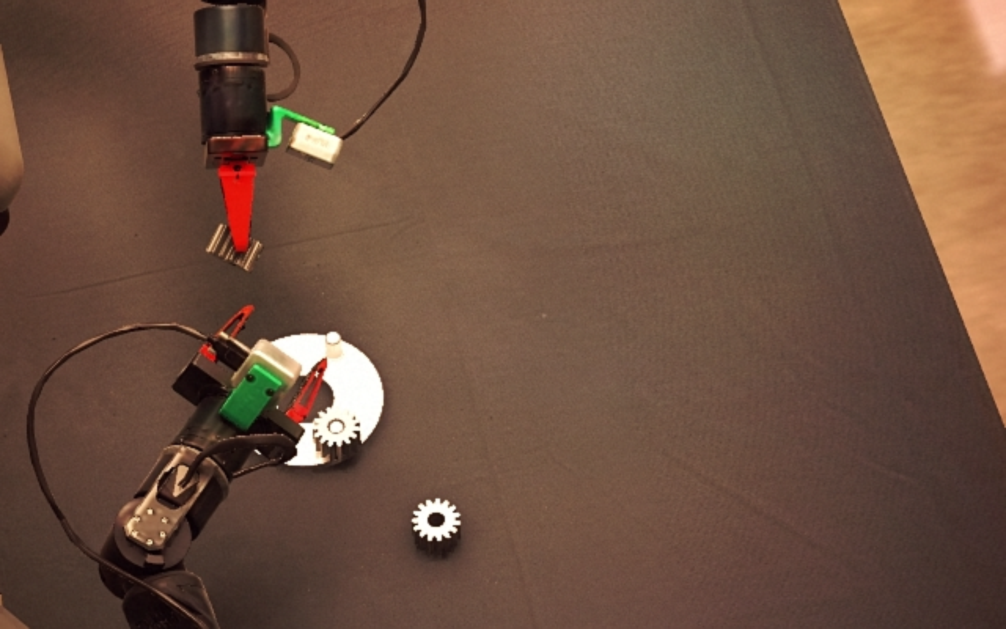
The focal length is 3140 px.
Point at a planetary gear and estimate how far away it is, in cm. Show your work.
Location: (352, 428)
Edges: (334, 410), (339, 460)
Size in the image = √((339 - 334)² + (460 - 410)²) = 50 px
True size ≈ 4.4 cm
Distance = focal length × true size / size in the image = 3140 × 4.4 / 50 = 276.3 cm
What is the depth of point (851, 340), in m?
2.826
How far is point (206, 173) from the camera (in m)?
2.932
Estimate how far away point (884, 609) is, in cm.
267.6
